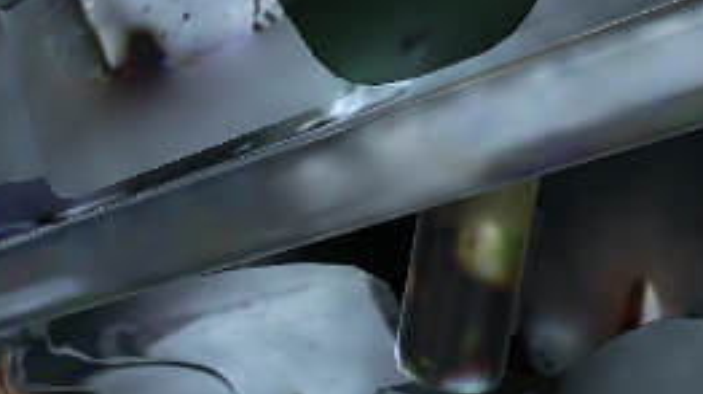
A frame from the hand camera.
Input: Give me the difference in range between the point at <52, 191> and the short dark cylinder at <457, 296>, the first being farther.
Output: 13.7 centimetres
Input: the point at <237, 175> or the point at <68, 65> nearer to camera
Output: The point at <237, 175>
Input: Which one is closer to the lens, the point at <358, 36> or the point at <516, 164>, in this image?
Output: The point at <516, 164>
